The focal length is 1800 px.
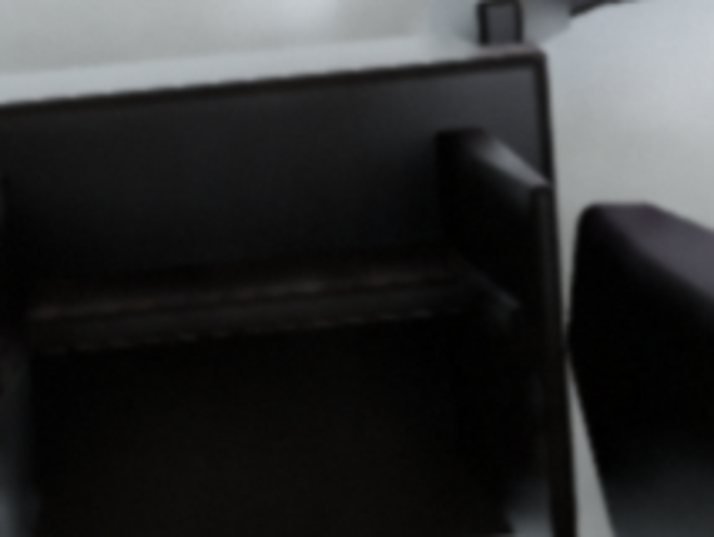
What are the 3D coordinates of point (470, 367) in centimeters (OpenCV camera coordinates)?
(0.7, 0.6, 10.9)

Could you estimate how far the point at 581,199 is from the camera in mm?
161

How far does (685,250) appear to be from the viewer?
10.0 cm

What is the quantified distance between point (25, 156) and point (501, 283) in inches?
1.21

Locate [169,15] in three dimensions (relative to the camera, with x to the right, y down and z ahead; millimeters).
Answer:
(-17, -23, 160)

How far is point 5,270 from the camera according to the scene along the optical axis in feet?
0.34

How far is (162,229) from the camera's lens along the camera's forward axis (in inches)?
4.35

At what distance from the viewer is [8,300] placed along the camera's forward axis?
103 mm

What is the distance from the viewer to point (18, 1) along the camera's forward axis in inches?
6.25

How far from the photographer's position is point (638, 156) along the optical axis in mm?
162

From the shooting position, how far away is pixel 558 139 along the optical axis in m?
0.16

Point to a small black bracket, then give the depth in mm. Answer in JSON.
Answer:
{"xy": [145, 377], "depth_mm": 112}

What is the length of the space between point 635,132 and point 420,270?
6.2 cm
